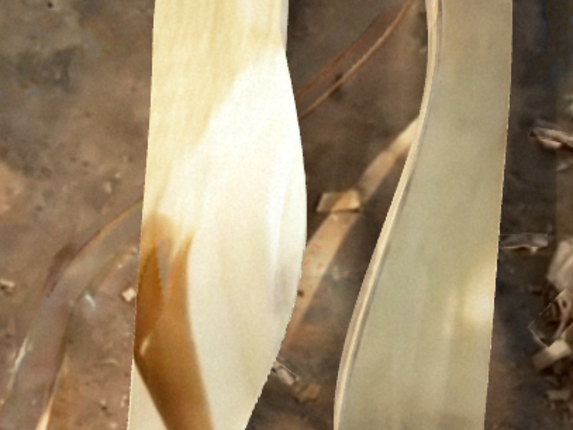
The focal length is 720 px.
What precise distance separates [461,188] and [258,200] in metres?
0.09

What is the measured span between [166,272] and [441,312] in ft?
0.34

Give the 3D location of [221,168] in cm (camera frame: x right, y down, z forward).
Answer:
(-2.4, -1.8, 27.0)

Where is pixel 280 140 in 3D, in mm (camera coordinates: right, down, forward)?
(-2, -28, 271)

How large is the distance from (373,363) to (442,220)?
0.06 meters

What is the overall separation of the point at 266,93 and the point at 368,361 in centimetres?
10.9

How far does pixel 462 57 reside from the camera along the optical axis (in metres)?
0.30

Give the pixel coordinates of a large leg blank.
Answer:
(216, 209)

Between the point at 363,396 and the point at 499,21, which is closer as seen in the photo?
the point at 363,396

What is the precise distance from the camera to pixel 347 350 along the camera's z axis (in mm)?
295

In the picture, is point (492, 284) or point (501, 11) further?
point (501, 11)

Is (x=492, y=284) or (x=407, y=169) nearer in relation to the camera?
(x=492, y=284)

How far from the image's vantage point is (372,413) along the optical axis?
0.873 ft

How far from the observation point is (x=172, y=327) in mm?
272

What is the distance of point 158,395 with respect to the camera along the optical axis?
0.28 meters

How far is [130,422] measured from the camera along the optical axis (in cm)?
28.4

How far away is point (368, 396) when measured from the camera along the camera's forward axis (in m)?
0.27

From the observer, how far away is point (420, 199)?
0.29 meters
